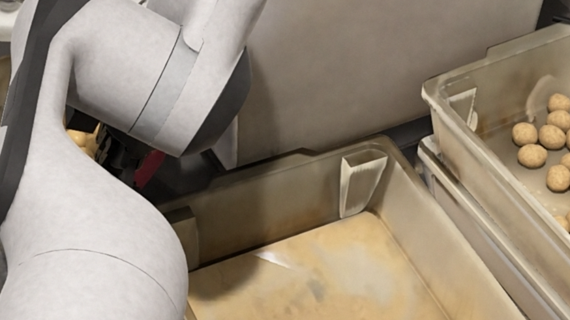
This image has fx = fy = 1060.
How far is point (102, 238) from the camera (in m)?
0.619
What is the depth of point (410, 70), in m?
1.190
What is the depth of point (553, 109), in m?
1.219
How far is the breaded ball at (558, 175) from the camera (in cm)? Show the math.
Actual size: about 2.9 cm
Endpoints: (558, 165), (558, 190)
Apparent size = 190 - 165 = 25 px
Depth = focal length * actual size / apparent size = 1060 * 2.9 / 25 = 123.0 cm
